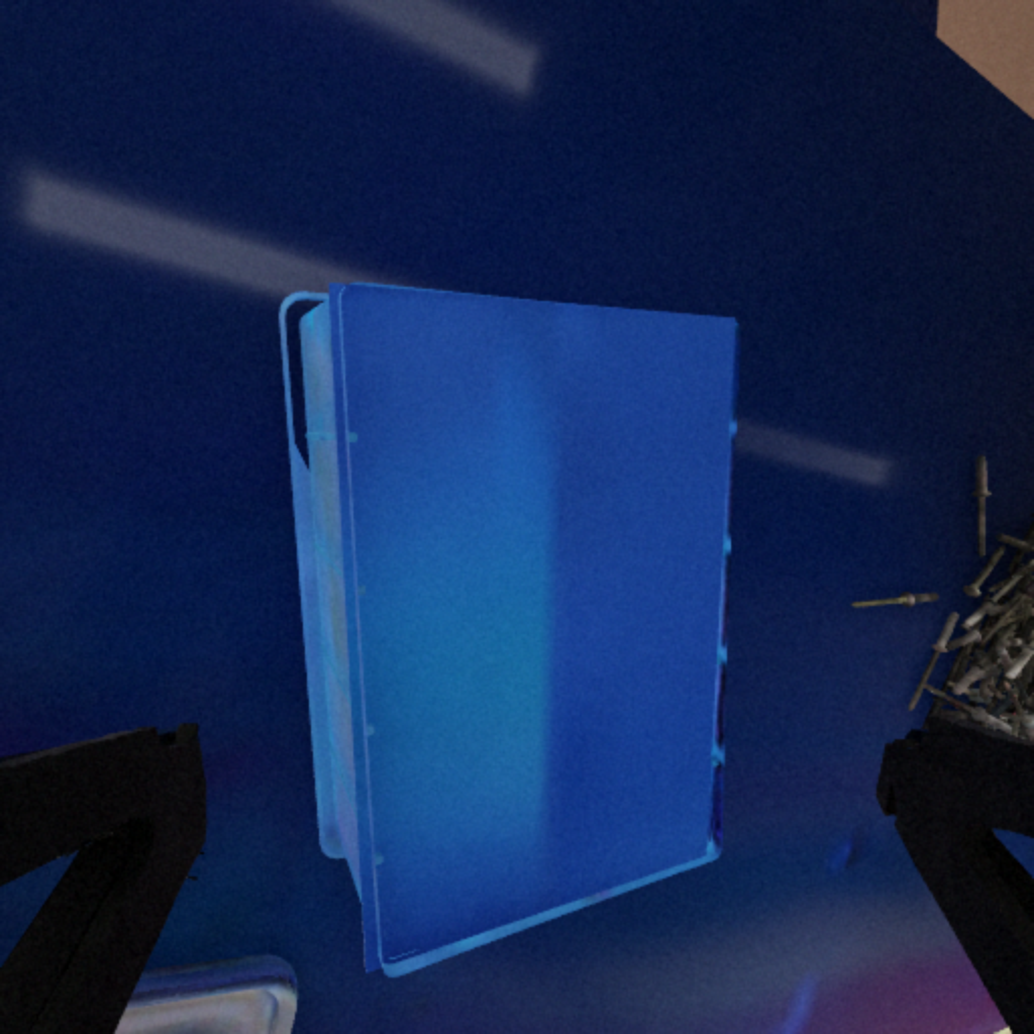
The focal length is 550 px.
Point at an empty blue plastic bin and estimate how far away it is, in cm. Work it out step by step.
Location: (538, 610)
Endpoints: (509, 297), (509, 935)
Size in the image = 935 − 297 = 638 px
Real size ≈ 13.4 cm
Distance from the camera = focal length × real size / size in the image = 550 × 13.4 / 638 = 11.6 cm
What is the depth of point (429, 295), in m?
0.096
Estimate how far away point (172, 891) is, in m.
0.065
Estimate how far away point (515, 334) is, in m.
0.103
